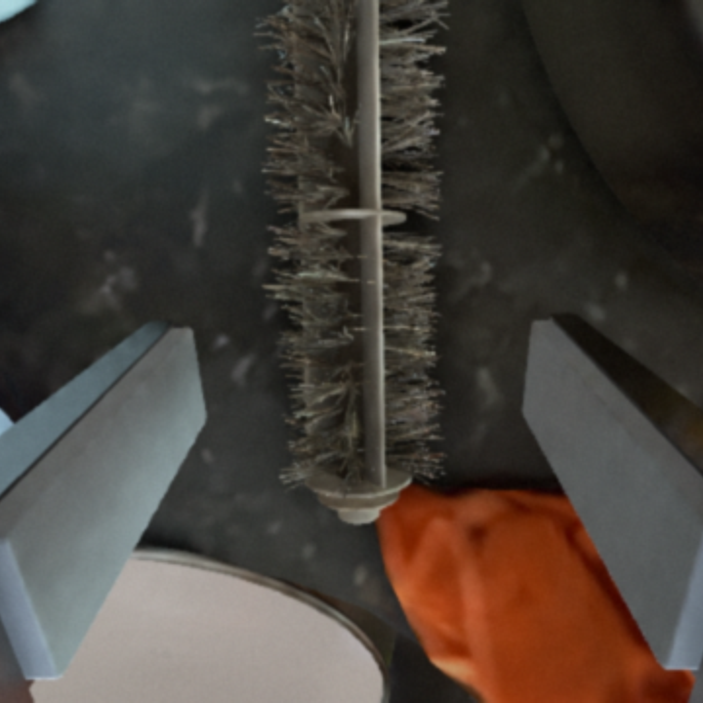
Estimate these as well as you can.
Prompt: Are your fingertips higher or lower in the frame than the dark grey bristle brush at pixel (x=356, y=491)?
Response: In the frame, the fingertips appear higher than the dark grey bristle brush at pixel (x=356, y=491).

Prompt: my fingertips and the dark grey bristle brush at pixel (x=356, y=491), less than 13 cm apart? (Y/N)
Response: Y.

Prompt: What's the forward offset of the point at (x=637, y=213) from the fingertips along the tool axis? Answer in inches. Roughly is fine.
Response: It's 3 in.

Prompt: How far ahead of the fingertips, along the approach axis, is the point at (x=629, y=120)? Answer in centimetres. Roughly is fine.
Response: Something like 5 cm.

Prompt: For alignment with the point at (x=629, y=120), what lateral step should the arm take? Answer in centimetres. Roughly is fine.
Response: 6 cm to the right or so.

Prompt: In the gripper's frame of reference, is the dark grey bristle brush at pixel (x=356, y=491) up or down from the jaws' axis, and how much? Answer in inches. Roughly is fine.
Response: Go 2 in down.

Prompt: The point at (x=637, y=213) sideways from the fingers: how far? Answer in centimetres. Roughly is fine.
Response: Roughly 8 cm to the right.

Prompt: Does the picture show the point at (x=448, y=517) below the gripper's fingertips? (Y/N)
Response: Y.

